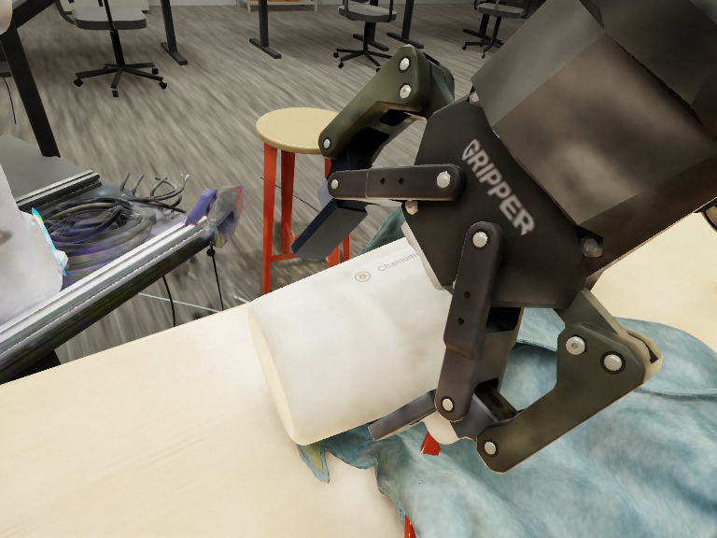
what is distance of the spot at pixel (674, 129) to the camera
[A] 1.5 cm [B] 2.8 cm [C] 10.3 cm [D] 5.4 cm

[C] 10.3 cm

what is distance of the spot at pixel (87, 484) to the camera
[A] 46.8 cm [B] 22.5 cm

[B] 22.5 cm

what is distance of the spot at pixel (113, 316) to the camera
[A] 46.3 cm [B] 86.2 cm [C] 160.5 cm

[C] 160.5 cm

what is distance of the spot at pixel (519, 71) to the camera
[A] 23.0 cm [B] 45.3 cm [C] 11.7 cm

[C] 11.7 cm

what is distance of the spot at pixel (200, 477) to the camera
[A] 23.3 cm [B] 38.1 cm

[A] 23.3 cm

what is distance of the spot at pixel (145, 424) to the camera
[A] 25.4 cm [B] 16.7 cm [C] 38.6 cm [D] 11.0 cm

[A] 25.4 cm

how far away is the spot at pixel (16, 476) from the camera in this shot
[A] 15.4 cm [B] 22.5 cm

[B] 22.5 cm

